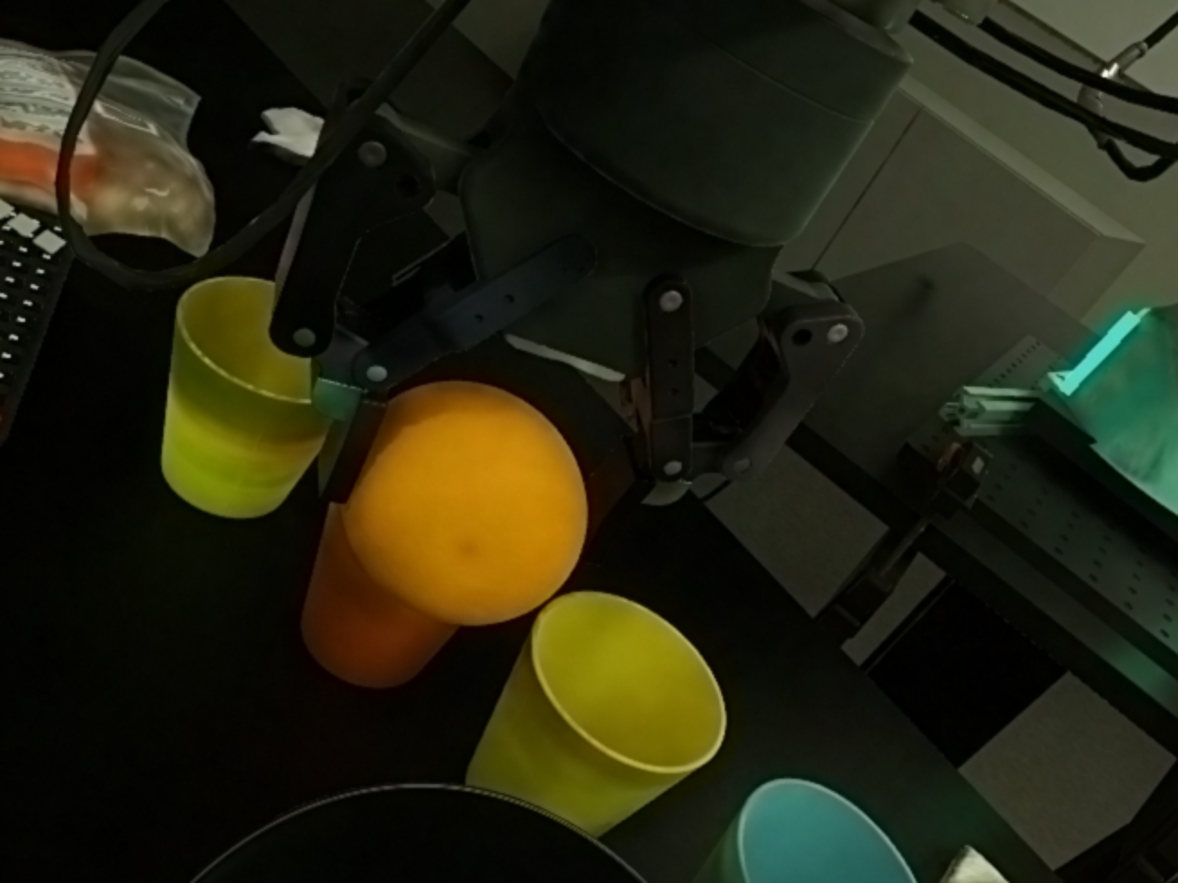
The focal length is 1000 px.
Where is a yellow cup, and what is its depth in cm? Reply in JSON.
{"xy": [612, 709], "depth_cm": 40.0}
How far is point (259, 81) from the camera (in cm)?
79.4
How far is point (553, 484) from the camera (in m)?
0.276
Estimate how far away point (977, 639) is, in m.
0.706
